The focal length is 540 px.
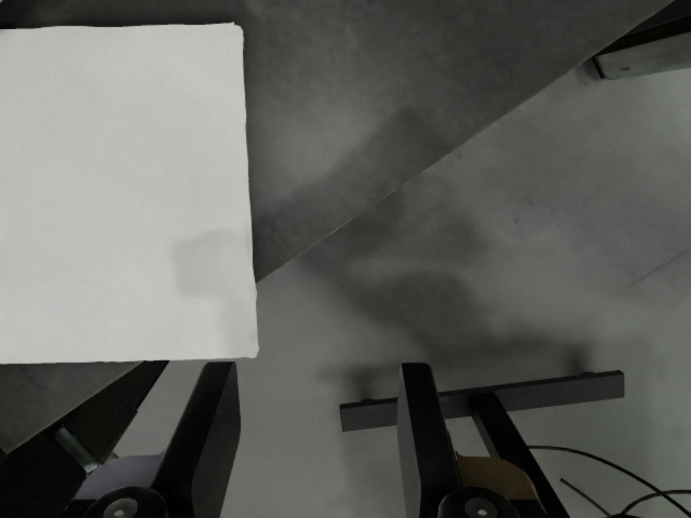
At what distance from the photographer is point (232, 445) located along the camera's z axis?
0.117 metres

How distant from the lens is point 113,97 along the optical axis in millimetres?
242

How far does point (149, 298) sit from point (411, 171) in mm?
143

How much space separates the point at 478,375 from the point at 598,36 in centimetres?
105.4

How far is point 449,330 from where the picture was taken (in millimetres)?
1188

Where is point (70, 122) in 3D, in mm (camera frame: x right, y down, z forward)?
(-125, -62, 244)

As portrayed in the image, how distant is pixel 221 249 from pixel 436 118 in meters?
0.119

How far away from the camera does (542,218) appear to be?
1132 millimetres

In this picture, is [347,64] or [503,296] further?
[503,296]

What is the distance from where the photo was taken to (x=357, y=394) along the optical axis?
4.002 feet

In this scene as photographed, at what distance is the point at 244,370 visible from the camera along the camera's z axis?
1.198m

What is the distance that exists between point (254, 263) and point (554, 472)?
1260mm

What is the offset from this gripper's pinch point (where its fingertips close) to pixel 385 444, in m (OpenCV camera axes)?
(0.100, 0.400, 1.129)

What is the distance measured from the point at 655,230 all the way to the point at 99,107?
118.7cm

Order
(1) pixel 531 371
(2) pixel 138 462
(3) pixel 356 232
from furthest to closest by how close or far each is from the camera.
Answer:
(1) pixel 531 371
(3) pixel 356 232
(2) pixel 138 462

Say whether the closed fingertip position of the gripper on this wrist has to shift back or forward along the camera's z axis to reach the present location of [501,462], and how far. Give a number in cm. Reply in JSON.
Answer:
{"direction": "back", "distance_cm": 3.1}

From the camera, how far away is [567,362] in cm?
121.4

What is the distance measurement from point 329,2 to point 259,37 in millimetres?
35

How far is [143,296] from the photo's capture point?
0.873ft

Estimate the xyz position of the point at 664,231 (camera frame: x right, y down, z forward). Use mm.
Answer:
(680, -59, 1145)

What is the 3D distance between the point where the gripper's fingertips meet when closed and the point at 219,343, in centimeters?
16.0

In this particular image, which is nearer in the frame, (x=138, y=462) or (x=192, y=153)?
(x=138, y=462)

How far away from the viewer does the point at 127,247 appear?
0.850 feet

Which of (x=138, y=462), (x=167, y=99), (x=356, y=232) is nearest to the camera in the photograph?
(x=138, y=462)

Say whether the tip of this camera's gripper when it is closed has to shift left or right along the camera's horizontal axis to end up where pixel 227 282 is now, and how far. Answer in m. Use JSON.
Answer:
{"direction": "left", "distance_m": 0.052}

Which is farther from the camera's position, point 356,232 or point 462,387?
point 462,387

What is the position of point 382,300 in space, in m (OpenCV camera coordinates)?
(0.081, 0.090, 1.167)
